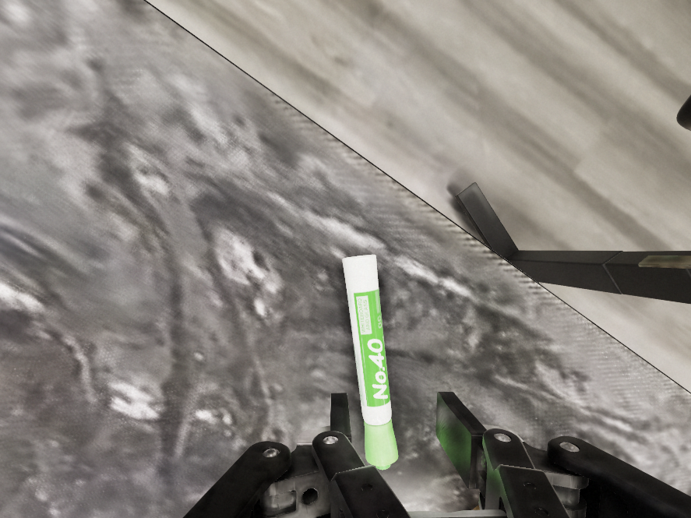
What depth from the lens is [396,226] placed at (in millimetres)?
203

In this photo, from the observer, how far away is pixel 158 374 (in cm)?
19.5

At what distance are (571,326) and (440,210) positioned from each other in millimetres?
1021

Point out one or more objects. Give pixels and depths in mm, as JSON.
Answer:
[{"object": "green pen", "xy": [373, 403], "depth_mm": 186}]

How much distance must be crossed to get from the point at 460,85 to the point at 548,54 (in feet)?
1.00

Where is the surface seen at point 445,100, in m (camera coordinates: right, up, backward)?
(0.321, 0.497, -1.190)

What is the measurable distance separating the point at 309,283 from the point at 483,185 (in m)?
1.14

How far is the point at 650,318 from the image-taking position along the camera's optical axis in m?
1.26

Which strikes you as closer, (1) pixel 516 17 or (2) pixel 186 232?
(2) pixel 186 232

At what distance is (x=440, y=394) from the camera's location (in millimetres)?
152

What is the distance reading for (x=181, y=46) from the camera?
192 mm

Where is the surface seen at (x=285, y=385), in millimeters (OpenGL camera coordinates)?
(-35, -74, -200)

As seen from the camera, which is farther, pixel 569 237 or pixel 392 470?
pixel 569 237

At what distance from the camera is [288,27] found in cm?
115.0

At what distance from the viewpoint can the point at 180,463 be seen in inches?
7.75

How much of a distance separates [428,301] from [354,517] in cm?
14.4

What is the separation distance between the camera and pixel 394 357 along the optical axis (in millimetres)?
204
